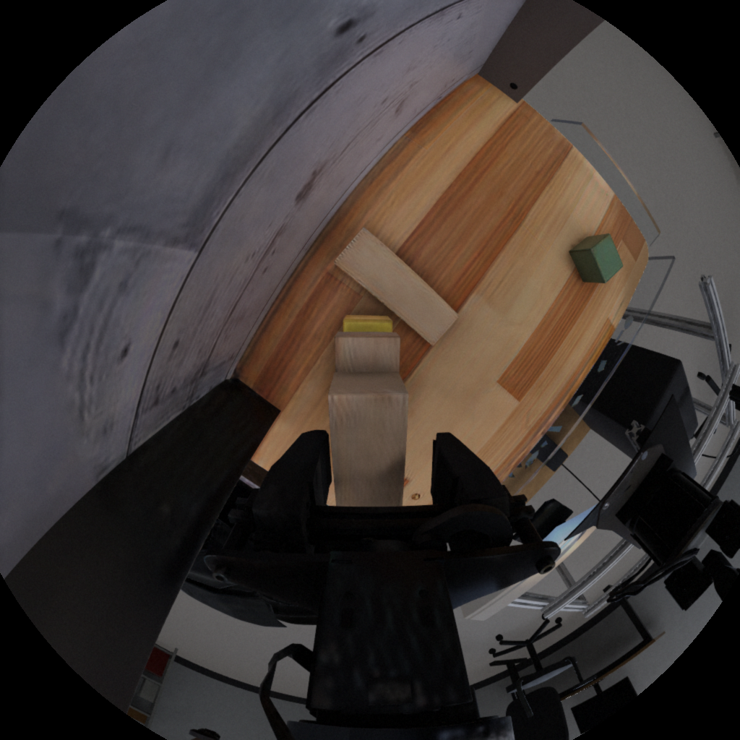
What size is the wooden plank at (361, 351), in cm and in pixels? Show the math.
Actual size: about 2.8 cm
Edge pixels: (335, 351), (399, 351)
Size in pixels = 399 - 335 = 64 px
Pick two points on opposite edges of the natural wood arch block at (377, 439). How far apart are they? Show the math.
Actual size: about 2.8 cm
Edge pixels: (330, 439), (406, 439)
Size in pixels = 406 - 330 = 76 px
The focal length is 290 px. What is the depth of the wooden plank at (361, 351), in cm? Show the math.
Depth = focal length * actual size / size in pixels = 290 * 2.8 / 64 = 12.7 cm
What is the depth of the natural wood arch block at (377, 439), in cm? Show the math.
Depth = focal length * actual size / size in pixels = 290 * 2.8 / 76 = 10.7 cm
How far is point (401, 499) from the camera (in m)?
0.115
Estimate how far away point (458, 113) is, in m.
0.154
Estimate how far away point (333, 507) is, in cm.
8.5
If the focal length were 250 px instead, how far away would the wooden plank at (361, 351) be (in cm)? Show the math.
Depth = focal length * actual size / size in pixels = 250 * 2.8 / 64 = 10.9 cm
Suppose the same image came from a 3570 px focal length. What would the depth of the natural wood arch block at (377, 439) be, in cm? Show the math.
Depth = focal length * actual size / size in pixels = 3570 * 2.8 / 76 = 131.5 cm
